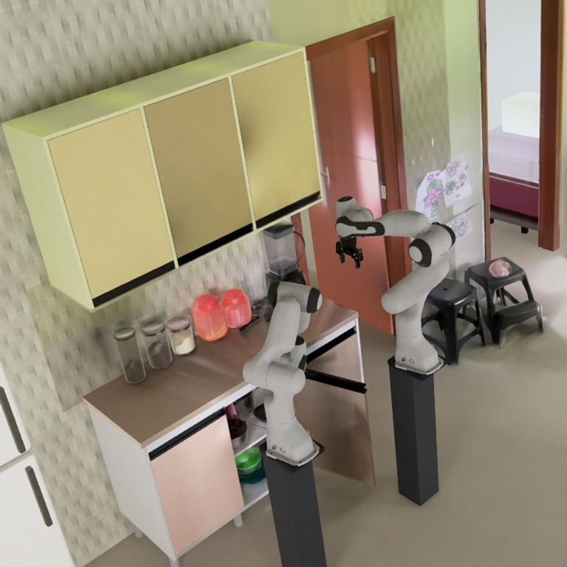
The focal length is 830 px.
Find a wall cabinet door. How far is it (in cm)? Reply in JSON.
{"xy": [187, 169], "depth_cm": 329.7}
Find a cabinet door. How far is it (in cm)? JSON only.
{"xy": [201, 459], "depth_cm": 362.0}
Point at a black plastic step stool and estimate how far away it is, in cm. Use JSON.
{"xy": [490, 283], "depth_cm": 506.4}
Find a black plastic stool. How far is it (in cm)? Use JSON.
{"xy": [449, 296], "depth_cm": 489.7}
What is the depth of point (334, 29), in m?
4.056
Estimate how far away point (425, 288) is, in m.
3.380
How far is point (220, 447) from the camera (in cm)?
367.8
